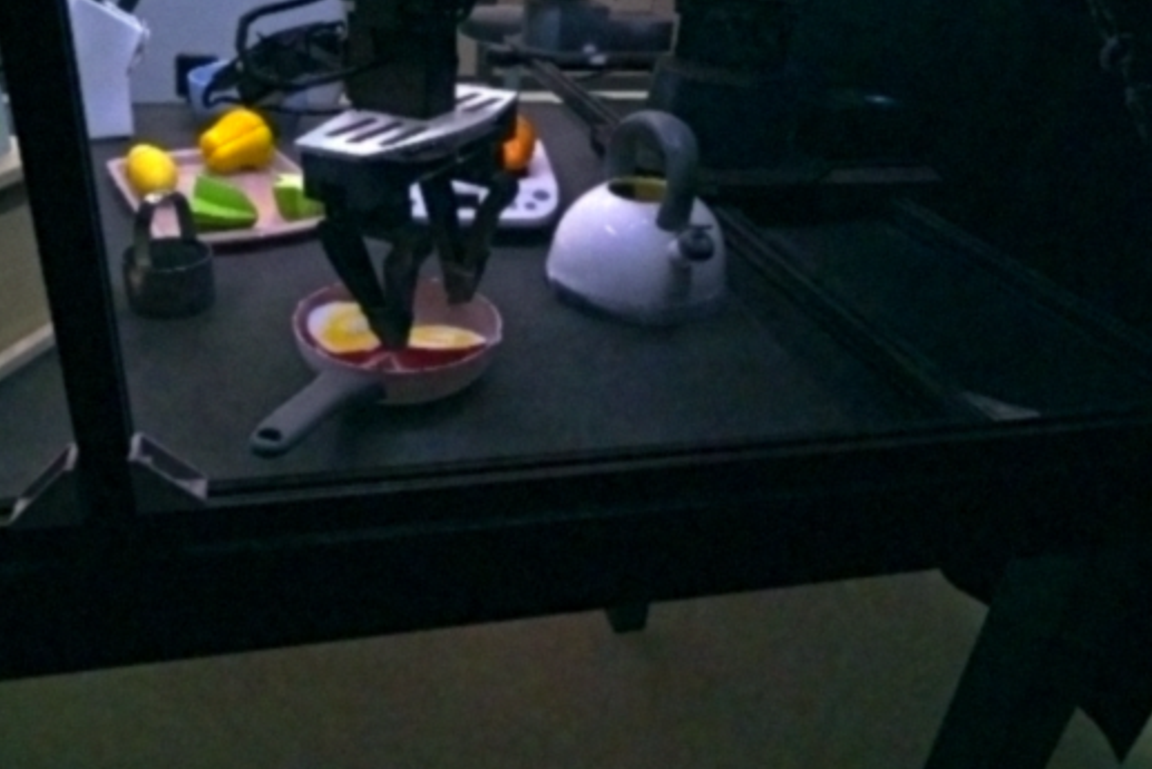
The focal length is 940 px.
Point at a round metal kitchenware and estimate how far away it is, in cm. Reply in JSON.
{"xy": [174, 281], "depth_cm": 57.8}
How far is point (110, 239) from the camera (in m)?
0.698
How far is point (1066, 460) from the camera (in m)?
0.499
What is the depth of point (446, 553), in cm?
43.1
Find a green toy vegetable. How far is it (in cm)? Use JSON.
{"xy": [217, 212], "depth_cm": 67.8}
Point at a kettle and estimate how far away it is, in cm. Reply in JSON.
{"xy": [645, 226], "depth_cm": 60.2}
